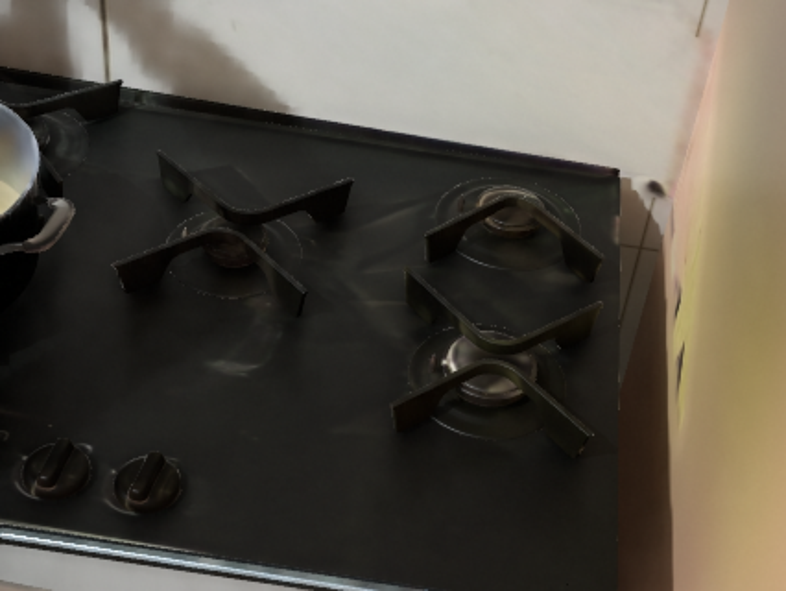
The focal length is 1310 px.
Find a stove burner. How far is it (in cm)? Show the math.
Location: (244, 261)
Endpoints: (203, 252), (248, 264)
Span in the image = √((248 - 203)² + (264 - 252)²) = 47 px
Physical span ≈ 4.6 cm
Depth = focal length · physical span / span in the image = 1310 · 4.6 / 47 = 128.2 cm
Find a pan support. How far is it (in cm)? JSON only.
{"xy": [133, 268], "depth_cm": 123.6}
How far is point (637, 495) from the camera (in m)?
1.46
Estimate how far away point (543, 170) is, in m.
1.48
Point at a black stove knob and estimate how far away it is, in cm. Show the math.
Location: (131, 484)
Endpoints: (116, 500), (176, 470)
Span in the image = √((176 - 116)² + (500 - 470)²) = 67 px
Physical span ≈ 5.3 cm
Depth = focal length · physical span / span in the image = 1310 · 5.3 / 67 = 103.6 cm
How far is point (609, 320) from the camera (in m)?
1.31
